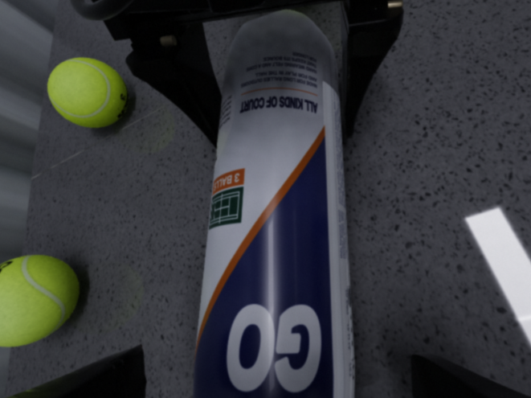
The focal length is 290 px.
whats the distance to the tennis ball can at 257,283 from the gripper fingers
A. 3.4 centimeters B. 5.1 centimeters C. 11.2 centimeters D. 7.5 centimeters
A. 3.4 centimeters
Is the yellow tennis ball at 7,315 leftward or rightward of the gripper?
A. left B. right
A. left
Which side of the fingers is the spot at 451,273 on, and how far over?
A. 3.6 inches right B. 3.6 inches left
A. 3.6 inches right
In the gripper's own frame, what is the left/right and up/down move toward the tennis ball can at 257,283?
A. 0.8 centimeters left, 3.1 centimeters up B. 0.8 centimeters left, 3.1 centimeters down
A. 0.8 centimeters left, 3.1 centimeters up
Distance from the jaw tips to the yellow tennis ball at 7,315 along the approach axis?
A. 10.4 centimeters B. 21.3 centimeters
A. 10.4 centimeters
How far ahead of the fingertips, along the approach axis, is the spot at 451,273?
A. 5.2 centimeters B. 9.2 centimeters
A. 5.2 centimeters
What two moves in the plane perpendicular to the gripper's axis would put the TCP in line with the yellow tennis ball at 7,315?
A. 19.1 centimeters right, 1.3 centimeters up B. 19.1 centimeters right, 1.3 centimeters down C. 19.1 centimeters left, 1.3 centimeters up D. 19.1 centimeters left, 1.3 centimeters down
D. 19.1 centimeters left, 1.3 centimeters down
